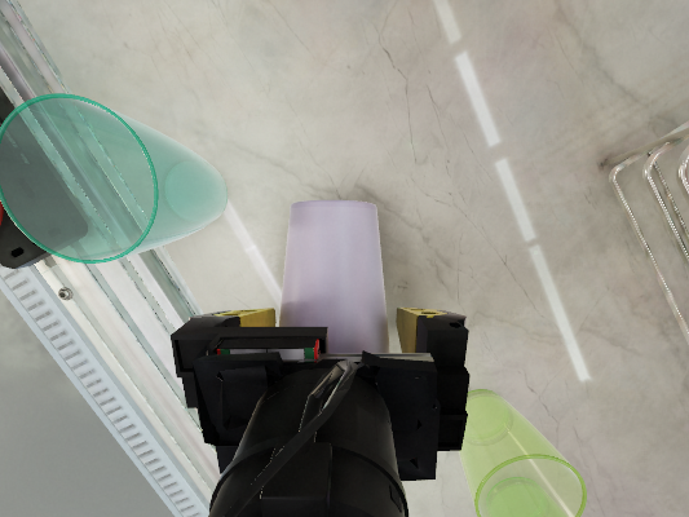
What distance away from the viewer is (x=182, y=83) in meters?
0.212

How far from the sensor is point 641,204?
212 millimetres

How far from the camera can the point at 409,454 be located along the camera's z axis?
0.391ft

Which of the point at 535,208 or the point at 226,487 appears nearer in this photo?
the point at 226,487

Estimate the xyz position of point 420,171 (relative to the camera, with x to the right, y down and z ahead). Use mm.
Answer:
(62, -70, 216)

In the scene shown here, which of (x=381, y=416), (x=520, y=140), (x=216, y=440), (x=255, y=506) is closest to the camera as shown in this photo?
(x=255, y=506)

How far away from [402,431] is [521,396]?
203 millimetres

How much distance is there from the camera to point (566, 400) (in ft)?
0.815

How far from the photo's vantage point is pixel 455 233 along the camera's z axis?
224 mm

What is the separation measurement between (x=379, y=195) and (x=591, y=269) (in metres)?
0.191

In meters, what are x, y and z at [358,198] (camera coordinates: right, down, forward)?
(0.012, -0.050, 0.222)

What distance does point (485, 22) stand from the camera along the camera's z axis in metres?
0.194

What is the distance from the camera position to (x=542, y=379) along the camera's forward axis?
245 mm

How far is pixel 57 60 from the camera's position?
8.42 inches

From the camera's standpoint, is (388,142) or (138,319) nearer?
(388,142)

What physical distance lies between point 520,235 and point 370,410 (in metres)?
0.201

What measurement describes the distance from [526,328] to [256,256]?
0.808 ft
